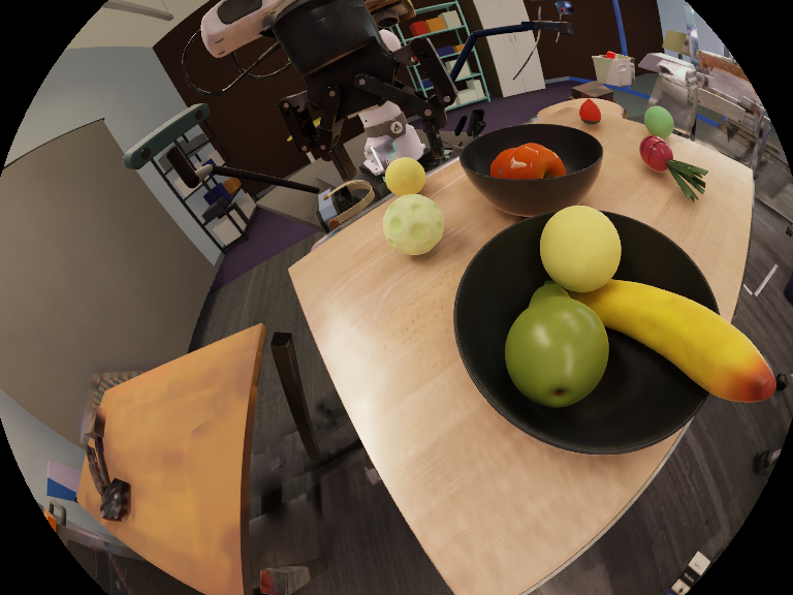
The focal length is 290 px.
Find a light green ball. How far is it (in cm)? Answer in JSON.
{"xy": [416, 215], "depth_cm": 26.4}
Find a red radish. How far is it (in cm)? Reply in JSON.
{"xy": [652, 155], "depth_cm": 23.4}
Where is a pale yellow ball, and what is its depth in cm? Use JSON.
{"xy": [584, 244], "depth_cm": 14.1}
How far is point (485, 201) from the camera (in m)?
0.34
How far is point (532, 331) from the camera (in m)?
0.14
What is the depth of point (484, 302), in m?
0.20
